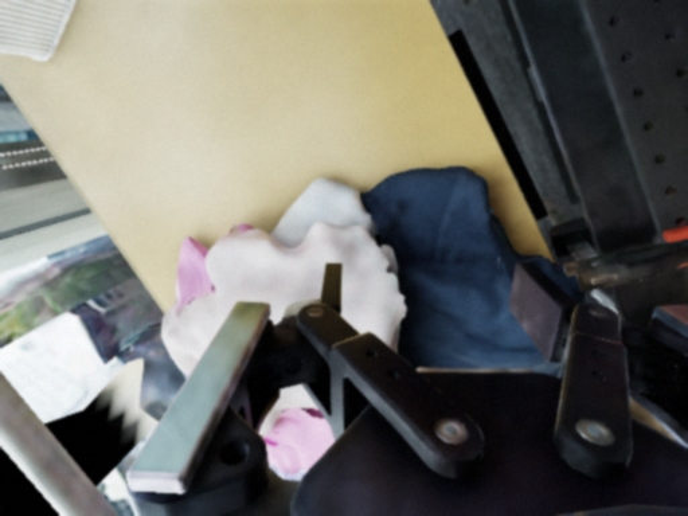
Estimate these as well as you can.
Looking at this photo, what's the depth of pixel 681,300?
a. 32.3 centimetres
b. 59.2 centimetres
a
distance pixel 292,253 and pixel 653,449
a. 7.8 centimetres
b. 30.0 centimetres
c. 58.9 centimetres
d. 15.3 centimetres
b
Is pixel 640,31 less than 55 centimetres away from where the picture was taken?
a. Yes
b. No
a
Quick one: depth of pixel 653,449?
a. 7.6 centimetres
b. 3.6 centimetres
a
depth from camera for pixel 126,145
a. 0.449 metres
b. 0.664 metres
a
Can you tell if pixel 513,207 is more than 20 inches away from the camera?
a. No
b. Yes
a
